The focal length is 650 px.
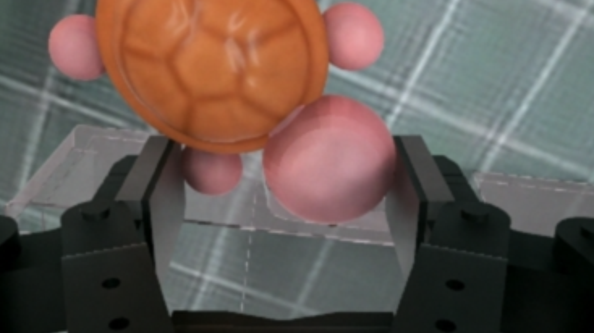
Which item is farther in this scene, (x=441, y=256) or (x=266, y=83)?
(x=266, y=83)

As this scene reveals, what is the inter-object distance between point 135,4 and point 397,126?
126mm

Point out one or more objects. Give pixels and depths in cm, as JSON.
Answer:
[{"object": "orange turtle toy", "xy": [203, 26], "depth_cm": 12.4}]

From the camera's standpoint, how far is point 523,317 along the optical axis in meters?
0.112

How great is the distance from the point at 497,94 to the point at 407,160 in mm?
103

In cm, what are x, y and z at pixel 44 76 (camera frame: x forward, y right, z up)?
(22.2, -8.7, 3.1)

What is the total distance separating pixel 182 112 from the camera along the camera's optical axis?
133 millimetres

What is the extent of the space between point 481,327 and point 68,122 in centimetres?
18.6

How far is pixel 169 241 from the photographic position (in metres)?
0.140

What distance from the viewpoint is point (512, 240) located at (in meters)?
0.116

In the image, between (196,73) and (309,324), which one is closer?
(309,324)

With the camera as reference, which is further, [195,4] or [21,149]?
[21,149]

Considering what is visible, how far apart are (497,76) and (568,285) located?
0.130m

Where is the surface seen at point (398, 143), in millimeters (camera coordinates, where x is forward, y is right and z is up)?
(147, 23, 5)

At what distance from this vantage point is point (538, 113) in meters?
0.230

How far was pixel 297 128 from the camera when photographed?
0.457 feet

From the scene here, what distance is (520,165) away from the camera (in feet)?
0.781

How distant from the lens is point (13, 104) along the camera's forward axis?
226 millimetres
